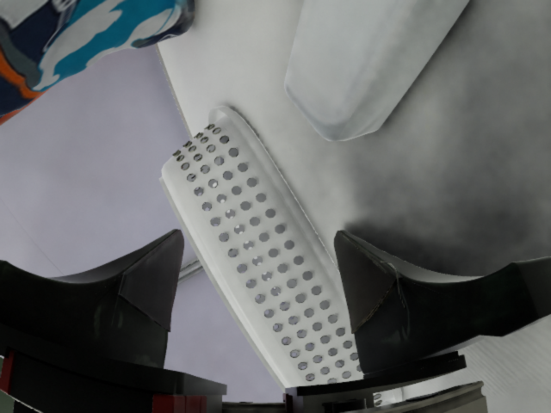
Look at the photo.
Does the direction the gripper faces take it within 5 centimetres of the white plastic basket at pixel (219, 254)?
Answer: Nope
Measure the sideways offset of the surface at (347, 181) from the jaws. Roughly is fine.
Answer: My estimate is 4 centimetres to the right.
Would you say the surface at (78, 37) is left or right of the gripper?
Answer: The answer is left.
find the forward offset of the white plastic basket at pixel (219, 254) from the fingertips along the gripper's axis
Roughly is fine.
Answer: 2 centimetres ahead.
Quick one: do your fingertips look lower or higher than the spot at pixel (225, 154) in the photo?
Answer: In the photo, the fingertips appear lower than the spot at pixel (225, 154).
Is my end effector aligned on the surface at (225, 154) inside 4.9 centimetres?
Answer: Yep
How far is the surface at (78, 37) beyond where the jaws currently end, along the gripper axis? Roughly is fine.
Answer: 8 centimetres more.
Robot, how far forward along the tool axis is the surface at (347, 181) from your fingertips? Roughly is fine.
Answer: 1 centimetre ahead.
